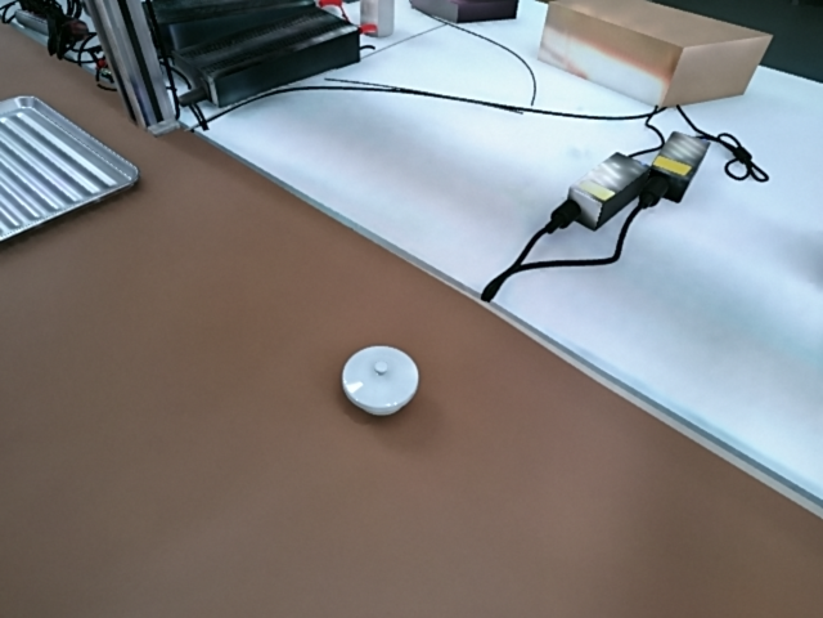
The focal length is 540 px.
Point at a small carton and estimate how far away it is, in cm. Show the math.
Pixel: (584, 37)
Endpoints: (544, 25), (749, 81)
Span in pixels = sqrt((749 - 544)^2 + (81 - 25)^2) = 213 px
Physical span: about 29.1 cm
Distance = focal length * physical span / span in pixels = 540 * 29.1 / 213 = 73.8 cm
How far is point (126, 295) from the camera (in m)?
0.446
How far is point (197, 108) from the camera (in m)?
0.648
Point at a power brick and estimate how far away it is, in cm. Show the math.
Pixel: (606, 198)
Endpoints: (592, 168), (624, 208)
Span in pixels = sqrt((624 - 592)^2 + (208 - 168)^2) = 51 px
Physical span: about 5.3 cm
Distance = focal length * physical span / span in pixels = 540 * 5.3 / 51 = 56.1 cm
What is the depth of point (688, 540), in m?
0.326
